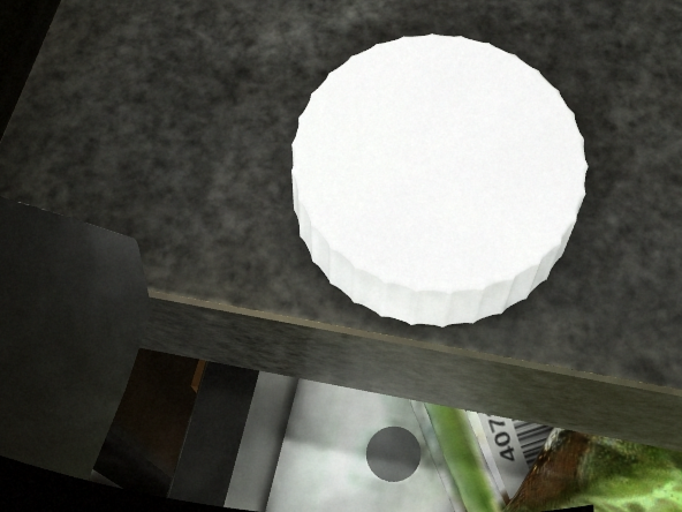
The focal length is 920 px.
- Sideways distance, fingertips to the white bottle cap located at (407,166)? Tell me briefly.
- From here, 3 millimetres to the left.
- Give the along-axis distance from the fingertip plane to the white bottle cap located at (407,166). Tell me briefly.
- Approximately 42 millimetres.
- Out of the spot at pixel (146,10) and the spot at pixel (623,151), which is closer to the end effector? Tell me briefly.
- the spot at pixel (623,151)
